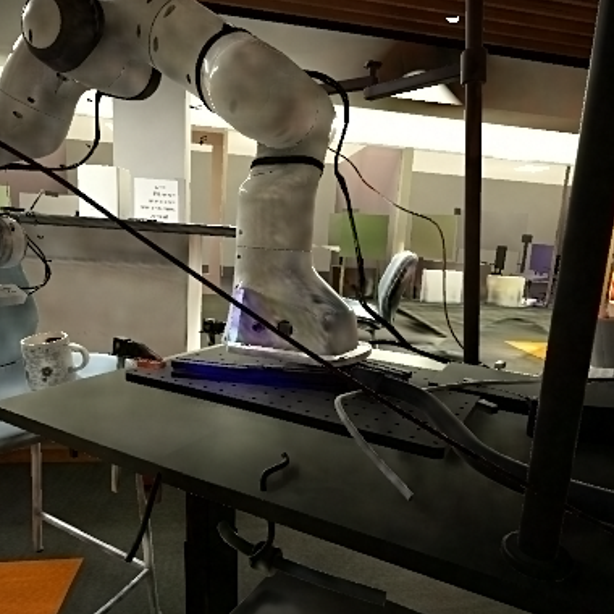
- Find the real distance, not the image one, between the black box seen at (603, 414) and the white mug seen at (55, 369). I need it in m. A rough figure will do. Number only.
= 1.01
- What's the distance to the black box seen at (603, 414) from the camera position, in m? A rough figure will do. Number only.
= 0.54
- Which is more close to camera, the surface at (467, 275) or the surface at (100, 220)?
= surface at (467, 275)
